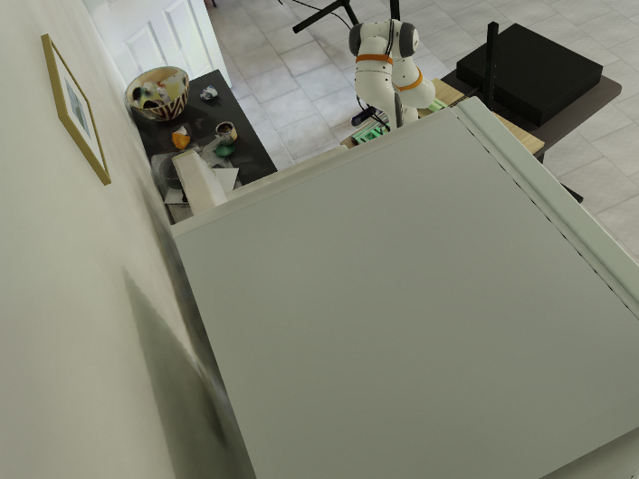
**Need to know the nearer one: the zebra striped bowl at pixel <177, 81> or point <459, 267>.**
point <459, 267>

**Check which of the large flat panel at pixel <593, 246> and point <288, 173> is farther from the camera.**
point <288, 173>

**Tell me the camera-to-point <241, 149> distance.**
about 2.79 m

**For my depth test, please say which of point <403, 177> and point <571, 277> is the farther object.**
point <403, 177>

